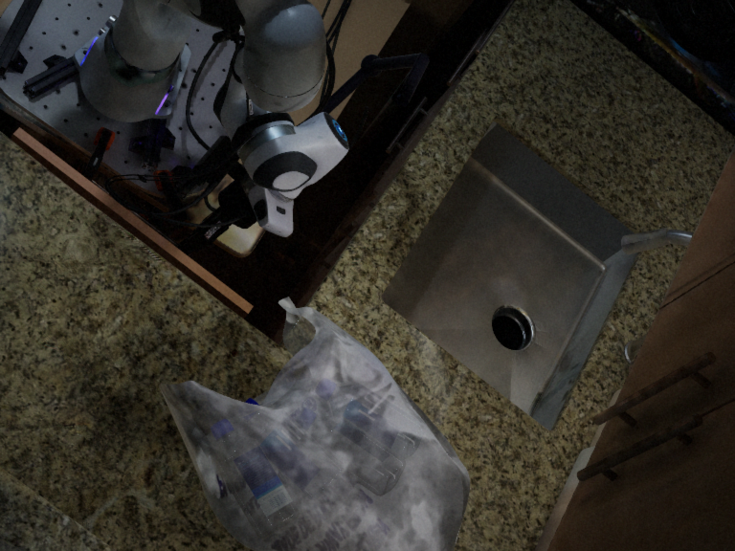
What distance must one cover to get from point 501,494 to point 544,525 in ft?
0.298

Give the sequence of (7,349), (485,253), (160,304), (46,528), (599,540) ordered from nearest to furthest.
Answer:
(599,540) → (46,528) → (7,349) → (160,304) → (485,253)

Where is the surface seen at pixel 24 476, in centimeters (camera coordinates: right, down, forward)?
(-47.7, 28.0, 179.4)

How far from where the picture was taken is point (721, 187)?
5.727 ft

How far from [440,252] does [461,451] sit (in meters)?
0.482

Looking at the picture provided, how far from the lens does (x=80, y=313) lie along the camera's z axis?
6.335 ft

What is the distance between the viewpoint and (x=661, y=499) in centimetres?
124.9

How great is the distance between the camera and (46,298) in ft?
6.288

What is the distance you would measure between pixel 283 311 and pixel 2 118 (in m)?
0.783

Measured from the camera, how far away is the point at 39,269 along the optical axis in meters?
1.931

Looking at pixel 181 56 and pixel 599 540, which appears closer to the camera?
pixel 599 540

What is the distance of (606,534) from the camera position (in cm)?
130.7

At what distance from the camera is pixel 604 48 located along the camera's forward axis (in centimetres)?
268.0

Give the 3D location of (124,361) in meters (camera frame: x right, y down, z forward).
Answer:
(-0.363, 0.128, 1.930)

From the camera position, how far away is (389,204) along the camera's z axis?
89.32 inches

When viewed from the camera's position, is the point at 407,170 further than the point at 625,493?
Yes

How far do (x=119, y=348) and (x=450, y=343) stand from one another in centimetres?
69.7

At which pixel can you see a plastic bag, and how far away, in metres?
[320, 487], 1.780 metres
